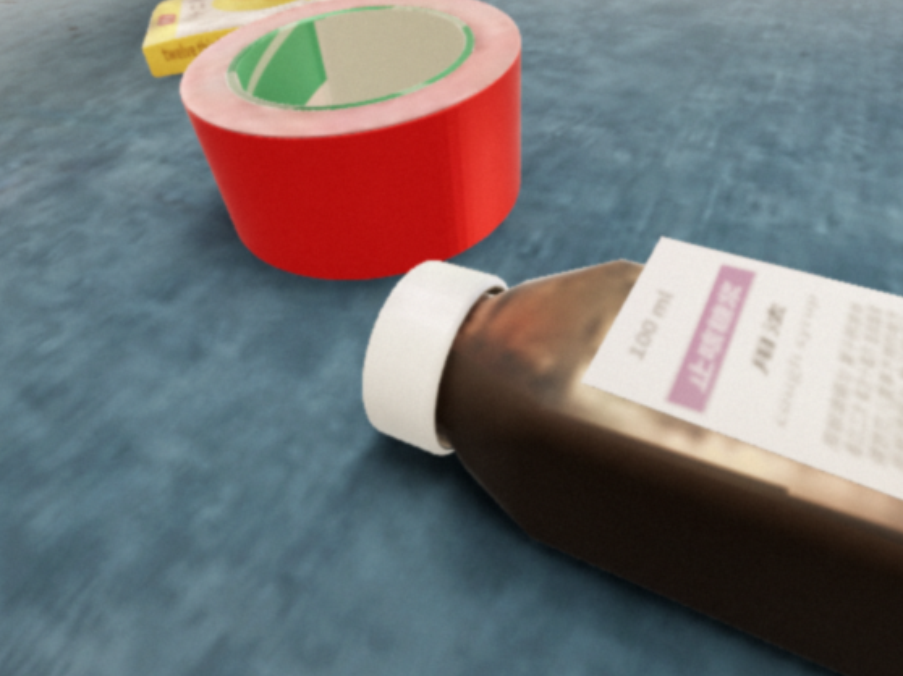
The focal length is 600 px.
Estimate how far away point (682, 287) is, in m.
0.10
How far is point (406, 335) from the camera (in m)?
0.11
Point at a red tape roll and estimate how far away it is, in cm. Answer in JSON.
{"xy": [317, 149], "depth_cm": 15.0}
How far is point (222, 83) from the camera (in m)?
0.17
